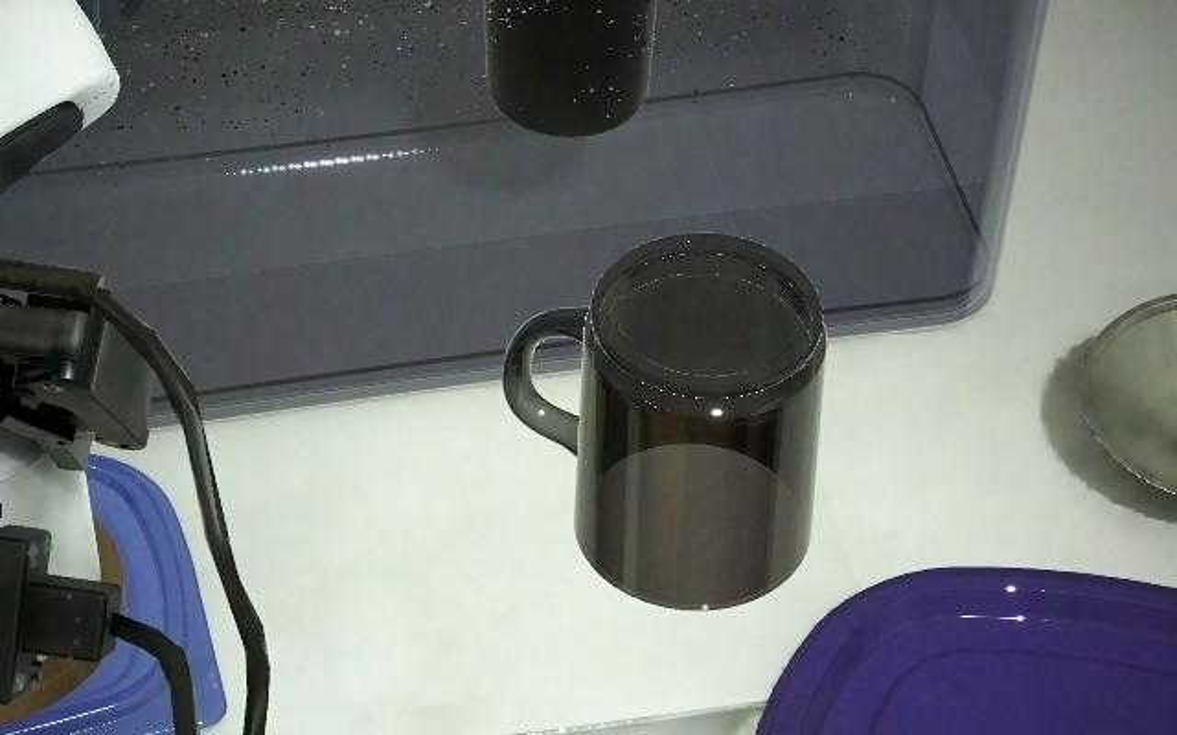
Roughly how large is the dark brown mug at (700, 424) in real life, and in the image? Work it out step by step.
Actual span ≈ 11.1 cm
Endpoints: (618, 259), (781, 585)
Span in the image = √((781 − 618)² + (585 − 259)²) = 364 px
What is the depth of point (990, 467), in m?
1.07
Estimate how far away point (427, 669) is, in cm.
100.6
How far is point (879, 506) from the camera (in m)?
1.06
